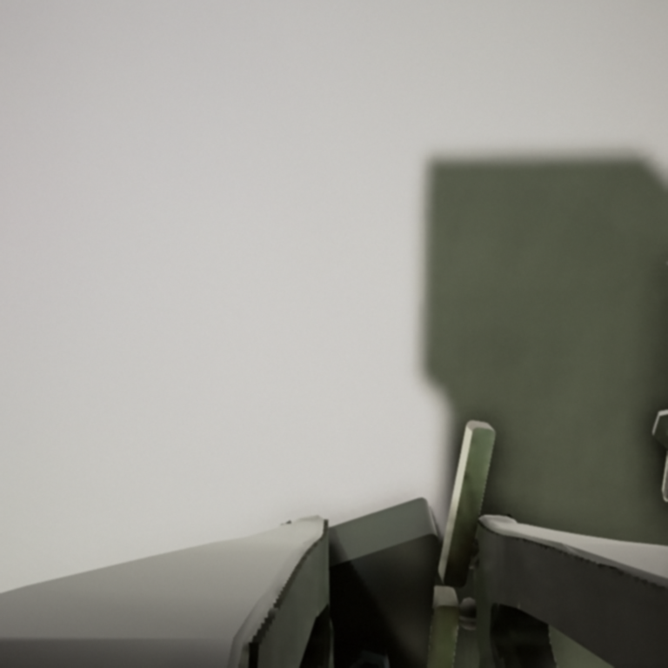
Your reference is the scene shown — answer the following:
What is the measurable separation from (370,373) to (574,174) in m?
0.037

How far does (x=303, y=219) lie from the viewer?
0.098m

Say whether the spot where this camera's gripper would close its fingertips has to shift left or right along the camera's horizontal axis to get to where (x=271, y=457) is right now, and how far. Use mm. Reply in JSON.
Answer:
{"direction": "left", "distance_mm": 18}

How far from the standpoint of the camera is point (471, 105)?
9.5 centimetres

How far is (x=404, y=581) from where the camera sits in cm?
9.3

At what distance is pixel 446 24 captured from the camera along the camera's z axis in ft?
0.306

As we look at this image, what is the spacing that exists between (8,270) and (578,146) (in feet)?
0.252

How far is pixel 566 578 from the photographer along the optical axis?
65 mm

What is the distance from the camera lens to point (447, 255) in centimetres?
9.9

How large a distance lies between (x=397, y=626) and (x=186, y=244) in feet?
0.186

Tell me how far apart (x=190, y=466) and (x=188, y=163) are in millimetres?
42

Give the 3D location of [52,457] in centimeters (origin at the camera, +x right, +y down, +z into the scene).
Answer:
(-4.0, 1.7, 10.5)

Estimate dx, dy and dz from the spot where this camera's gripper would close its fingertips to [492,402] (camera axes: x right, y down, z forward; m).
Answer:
(0.013, -0.022, 0.000)

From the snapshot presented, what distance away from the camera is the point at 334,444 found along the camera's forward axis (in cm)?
10.4

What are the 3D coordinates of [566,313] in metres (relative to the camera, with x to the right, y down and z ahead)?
(0.031, -0.003, 0.100)

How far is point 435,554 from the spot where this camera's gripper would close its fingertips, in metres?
0.011

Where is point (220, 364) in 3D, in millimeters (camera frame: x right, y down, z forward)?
(-16, 4, 102)

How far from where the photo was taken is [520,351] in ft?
0.333

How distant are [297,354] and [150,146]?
3.3 centimetres

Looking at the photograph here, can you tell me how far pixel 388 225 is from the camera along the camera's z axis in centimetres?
9.8

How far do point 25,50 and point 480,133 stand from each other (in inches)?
2.31
